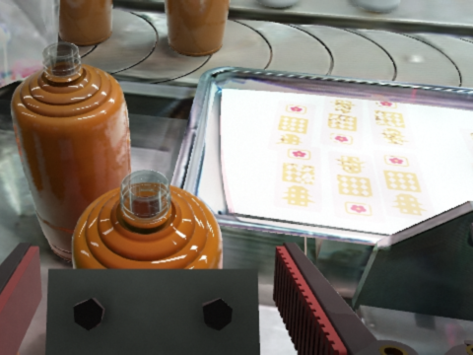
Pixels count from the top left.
Aiming the end effector at the orange-brown bottle at column 49, row 119 requires, in the camera image, a move up.
The alignment correction needed for pixel column 144, row 261 in the gripper's own frame is 0.7 cm left and 2.4 cm down.
Projected onto the approach axis, the distance from the fingertips to the orange-brown bottle at column 49, row 119 comes to 16.6 cm.
Pixel column 144, row 261 lies ahead of the gripper tips, along the gripper axis, by 5.1 cm.
Centering the tool tip on the orange-brown bottle at column 49, row 119 calls for a sideways translation of 7.5 cm left.
